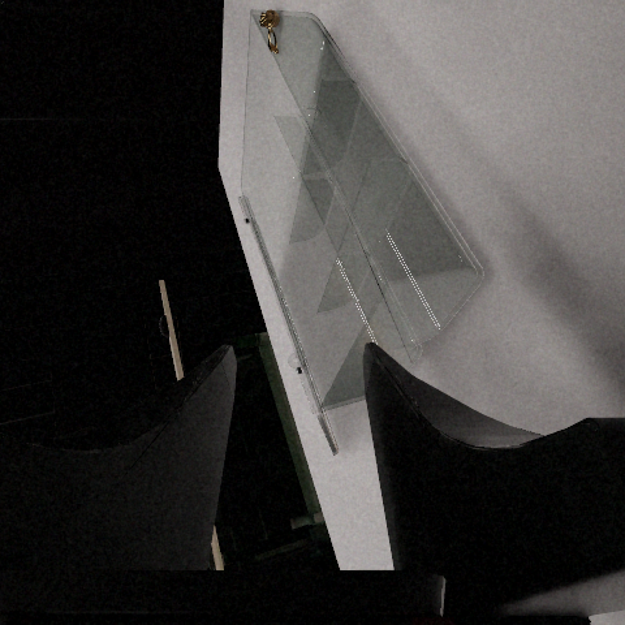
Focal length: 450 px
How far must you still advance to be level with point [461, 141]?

Roughly 7 cm.

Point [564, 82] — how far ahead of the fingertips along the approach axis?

Roughly 4 cm.

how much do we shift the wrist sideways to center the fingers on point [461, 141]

It comes to 6 cm right.

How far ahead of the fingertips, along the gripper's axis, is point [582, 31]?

Still 5 cm.

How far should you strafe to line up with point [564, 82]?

I'd say 8 cm right.

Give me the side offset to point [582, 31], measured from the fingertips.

That's 8 cm right.

